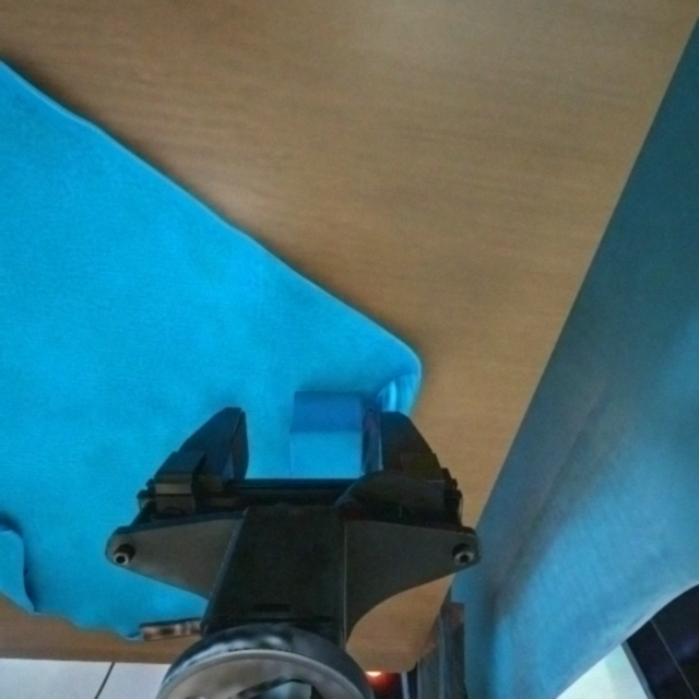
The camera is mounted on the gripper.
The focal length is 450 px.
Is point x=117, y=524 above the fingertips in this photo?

no

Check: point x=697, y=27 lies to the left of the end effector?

no

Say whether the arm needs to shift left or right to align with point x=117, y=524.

left

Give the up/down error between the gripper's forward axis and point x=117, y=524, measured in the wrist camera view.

76 millimeters down

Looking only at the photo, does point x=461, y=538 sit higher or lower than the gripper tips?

lower

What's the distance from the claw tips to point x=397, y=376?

46 millimeters

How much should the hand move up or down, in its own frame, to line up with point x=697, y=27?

175 millimeters up

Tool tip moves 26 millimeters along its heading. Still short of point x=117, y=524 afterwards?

yes

